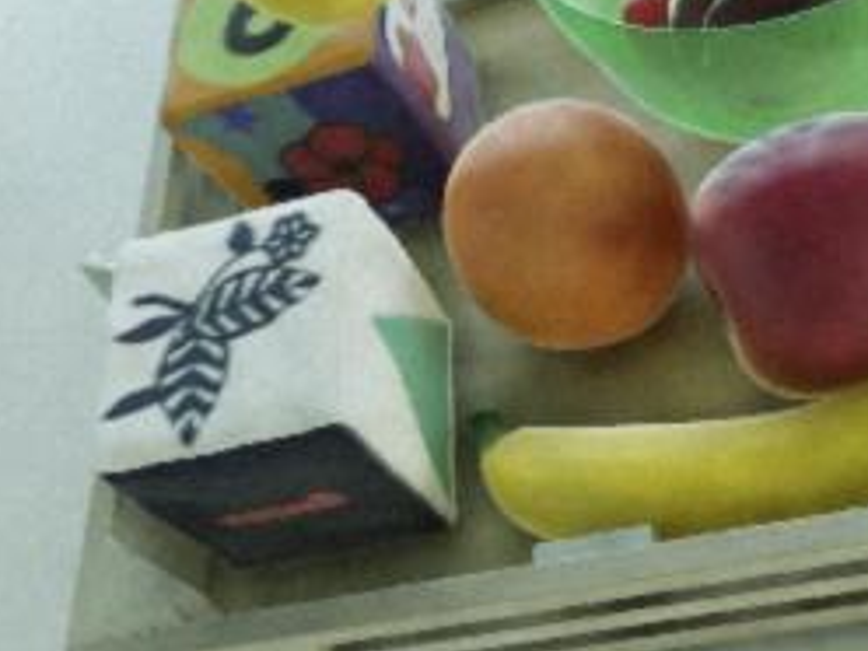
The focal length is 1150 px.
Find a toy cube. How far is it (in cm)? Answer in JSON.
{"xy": [218, 334], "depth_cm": 31.1}
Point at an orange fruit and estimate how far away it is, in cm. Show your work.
Position in the image: (526, 218)
Endpoints: (567, 98), (567, 350)
Span in pixels = 350 - 98 = 252 px
Physical span ≈ 7.2 cm
Depth = focal length * physical span / span in pixels = 1150 * 7.2 / 252 = 32.9 cm
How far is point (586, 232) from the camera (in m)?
0.314
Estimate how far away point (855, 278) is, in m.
0.284
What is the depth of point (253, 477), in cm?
30.4
